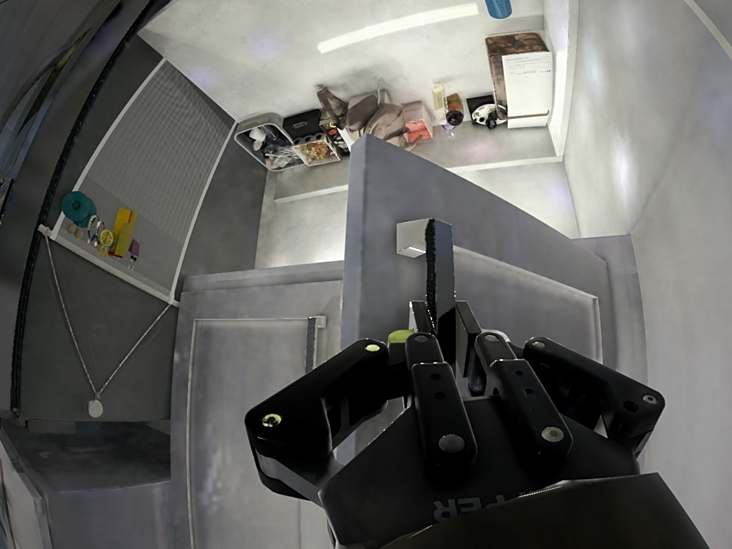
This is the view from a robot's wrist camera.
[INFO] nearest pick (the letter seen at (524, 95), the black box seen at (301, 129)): The letter
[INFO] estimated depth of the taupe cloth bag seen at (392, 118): 730 mm
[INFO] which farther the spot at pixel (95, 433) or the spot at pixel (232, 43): The spot at pixel (95, 433)
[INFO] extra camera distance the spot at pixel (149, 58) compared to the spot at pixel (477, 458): 530 mm
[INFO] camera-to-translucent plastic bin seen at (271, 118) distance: 853 mm
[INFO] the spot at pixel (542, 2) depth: 475 mm
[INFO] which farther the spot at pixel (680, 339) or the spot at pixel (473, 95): The spot at pixel (473, 95)
